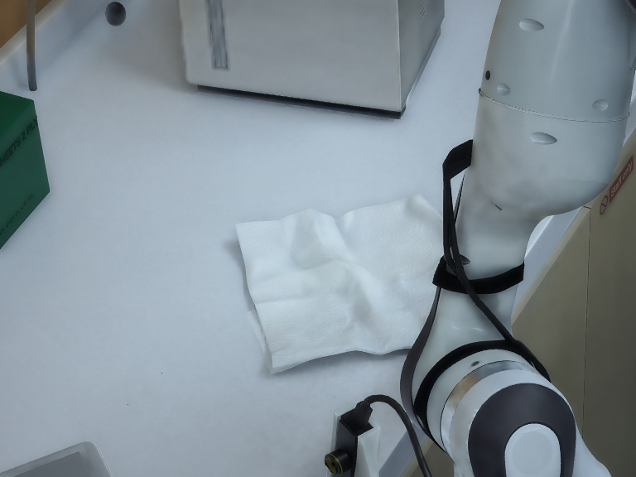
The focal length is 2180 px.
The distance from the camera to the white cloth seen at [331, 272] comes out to 6.7 feet.
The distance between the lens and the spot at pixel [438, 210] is 7.1 feet.
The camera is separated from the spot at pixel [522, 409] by 5.3 feet.
